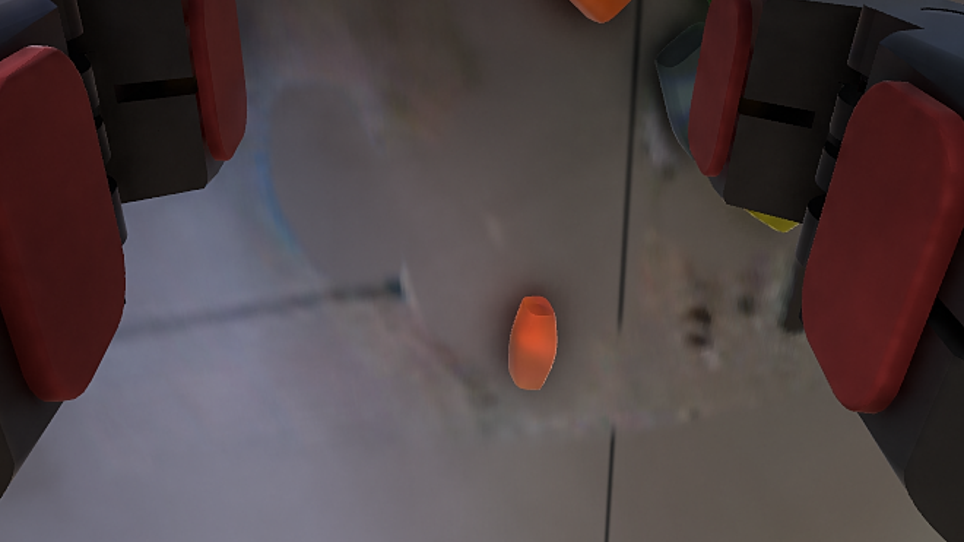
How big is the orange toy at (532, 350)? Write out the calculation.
True span ≈ 3.1 cm
Opposite edges: (532, 296), (532, 390)
Span in the image = 390 - 296 = 94 px
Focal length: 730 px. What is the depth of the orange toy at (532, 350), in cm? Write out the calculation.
Distance from the camera = focal length × true span / span in the image = 730 × 3.1 / 94 = 24.1 cm
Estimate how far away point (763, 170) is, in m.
0.13
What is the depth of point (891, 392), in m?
0.08
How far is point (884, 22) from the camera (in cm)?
10.1
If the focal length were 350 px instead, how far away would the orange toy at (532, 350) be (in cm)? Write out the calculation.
Distance from the camera = focal length × true span / span in the image = 350 × 3.1 / 94 = 11.5 cm
